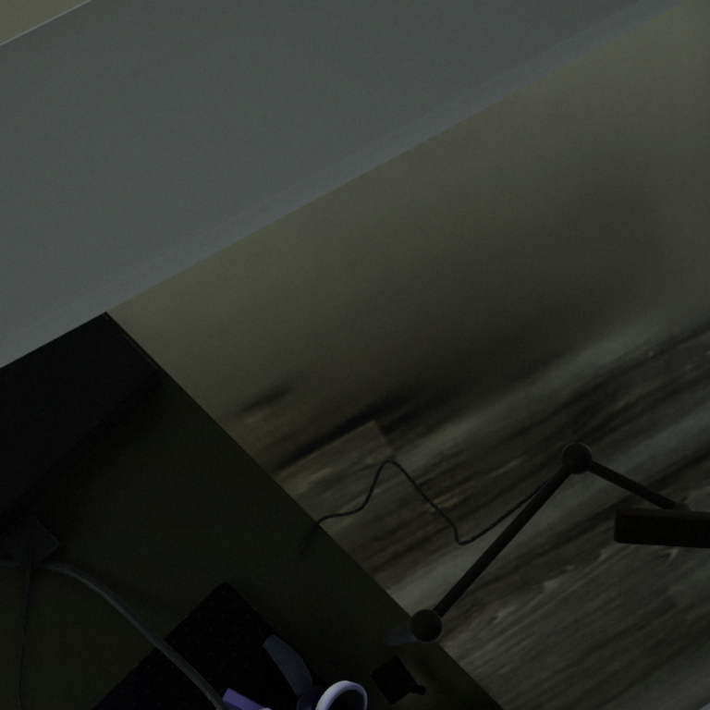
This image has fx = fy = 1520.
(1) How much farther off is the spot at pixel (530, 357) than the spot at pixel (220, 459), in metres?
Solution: 0.83
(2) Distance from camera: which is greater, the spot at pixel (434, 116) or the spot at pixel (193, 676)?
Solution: spot at pixel (193, 676)
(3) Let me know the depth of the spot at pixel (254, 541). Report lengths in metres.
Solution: 2.28
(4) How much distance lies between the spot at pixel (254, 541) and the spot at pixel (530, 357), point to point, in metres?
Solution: 1.03
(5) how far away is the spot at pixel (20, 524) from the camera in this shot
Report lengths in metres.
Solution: 2.24
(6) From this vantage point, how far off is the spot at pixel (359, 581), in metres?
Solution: 2.27
